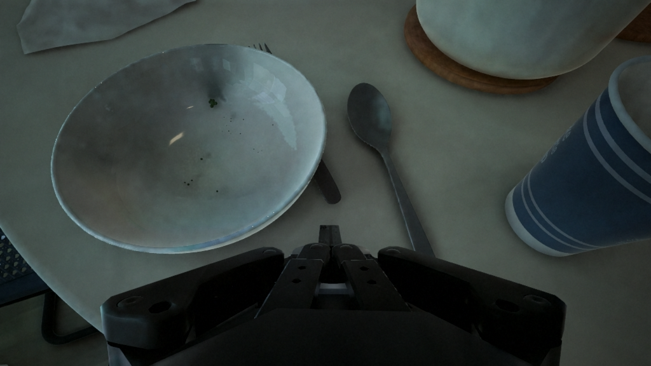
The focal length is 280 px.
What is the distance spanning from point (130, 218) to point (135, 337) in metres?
0.15

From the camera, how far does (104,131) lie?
21.5 cm

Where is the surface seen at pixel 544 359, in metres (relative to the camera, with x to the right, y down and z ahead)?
(0.053, 0.043, 0.069)

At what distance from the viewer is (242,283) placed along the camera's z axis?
0.11 metres

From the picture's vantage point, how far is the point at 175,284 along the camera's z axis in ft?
0.28

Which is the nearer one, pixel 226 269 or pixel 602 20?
pixel 226 269

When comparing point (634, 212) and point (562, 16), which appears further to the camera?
point (562, 16)

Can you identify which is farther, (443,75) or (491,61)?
(443,75)

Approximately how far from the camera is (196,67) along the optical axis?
247mm

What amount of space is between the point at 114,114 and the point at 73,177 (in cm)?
6.3

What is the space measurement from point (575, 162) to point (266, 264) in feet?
0.57

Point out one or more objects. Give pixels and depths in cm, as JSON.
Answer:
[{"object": "grey fork", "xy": [325, 180], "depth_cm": 23.4}, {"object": "white bowl", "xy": [120, 164], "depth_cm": 21.6}, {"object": "grey spoon", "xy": [365, 120], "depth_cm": 26.7}]

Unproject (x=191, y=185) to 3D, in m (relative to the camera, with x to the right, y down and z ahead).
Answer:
(-0.105, 0.002, 0.223)

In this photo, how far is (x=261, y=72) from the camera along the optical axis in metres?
0.25

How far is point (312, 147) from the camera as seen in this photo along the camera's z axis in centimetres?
21.3

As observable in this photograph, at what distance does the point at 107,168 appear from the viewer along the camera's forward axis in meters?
0.21

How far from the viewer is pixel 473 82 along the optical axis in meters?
0.29

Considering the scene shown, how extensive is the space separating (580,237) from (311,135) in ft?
0.62
